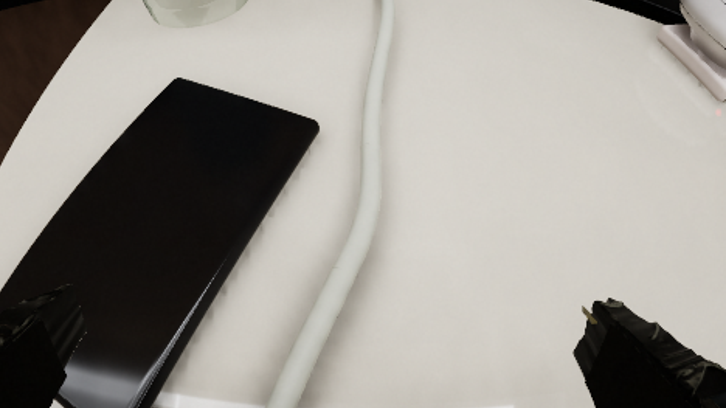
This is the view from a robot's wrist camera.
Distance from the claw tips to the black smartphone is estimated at 7 cm.
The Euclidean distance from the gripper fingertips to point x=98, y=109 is 16 cm.
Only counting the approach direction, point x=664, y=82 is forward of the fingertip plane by 16 cm.
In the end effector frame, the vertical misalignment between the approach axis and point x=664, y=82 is 5 cm up.
